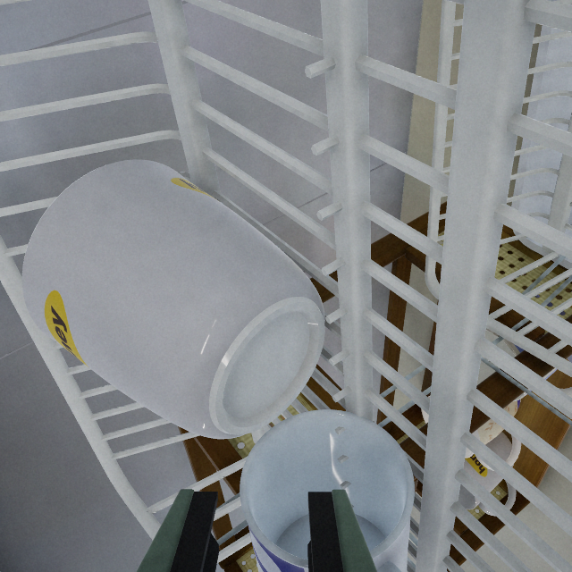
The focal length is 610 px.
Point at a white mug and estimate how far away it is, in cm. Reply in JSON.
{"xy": [115, 281], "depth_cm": 20.2}
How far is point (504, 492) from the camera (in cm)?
81.6
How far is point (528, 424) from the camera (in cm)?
72.5
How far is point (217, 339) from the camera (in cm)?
18.7
